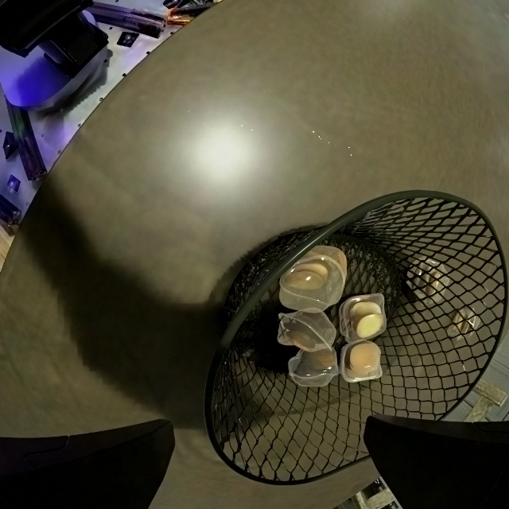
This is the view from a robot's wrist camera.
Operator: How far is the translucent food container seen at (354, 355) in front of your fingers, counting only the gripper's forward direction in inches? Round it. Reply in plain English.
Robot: About 5 in along the axis.
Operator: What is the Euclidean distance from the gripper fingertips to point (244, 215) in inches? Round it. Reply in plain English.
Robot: Approximately 6 in.
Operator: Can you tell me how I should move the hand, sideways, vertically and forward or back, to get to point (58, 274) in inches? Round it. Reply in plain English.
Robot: 6 in left, 2 in up and 4 in forward from the fingertips.
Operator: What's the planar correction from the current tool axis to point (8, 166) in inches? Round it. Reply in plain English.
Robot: Needs 13 in left and 7 in up to point at point (8, 166).
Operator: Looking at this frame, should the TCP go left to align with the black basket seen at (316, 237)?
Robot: No
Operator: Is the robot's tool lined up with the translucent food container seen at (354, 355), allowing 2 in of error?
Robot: No
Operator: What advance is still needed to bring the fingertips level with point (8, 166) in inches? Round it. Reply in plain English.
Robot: About 5 in along the axis.
